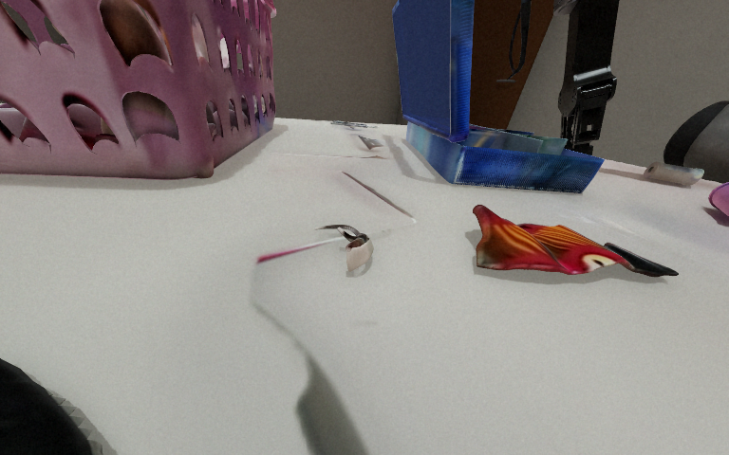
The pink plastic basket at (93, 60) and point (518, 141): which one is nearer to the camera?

The pink plastic basket at (93, 60)

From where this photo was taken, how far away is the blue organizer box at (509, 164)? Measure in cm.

Around 15.9 centimeters

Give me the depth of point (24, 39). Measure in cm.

Around 8.2 centimeters

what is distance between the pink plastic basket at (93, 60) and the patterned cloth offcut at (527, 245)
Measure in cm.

Around 19.1 centimeters

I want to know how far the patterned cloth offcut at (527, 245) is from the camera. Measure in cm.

Around 8.1 centimeters

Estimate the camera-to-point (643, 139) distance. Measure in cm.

Around 129.8 centimeters

